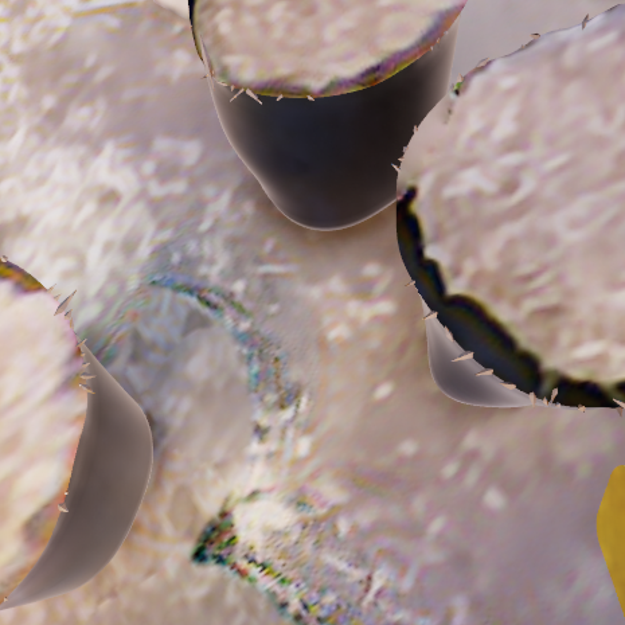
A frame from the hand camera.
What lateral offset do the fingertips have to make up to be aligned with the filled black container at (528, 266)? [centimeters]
Close to 6.2 centimeters right.
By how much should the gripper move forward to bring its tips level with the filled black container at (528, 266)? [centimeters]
7.9 centimeters or so.
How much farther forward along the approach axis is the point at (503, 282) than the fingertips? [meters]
0.078 meters from the fingertips.
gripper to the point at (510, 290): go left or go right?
I'm going with right.
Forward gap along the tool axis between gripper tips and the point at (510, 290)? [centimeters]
Approx. 7.6 centimeters.
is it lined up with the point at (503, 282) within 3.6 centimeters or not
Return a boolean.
False
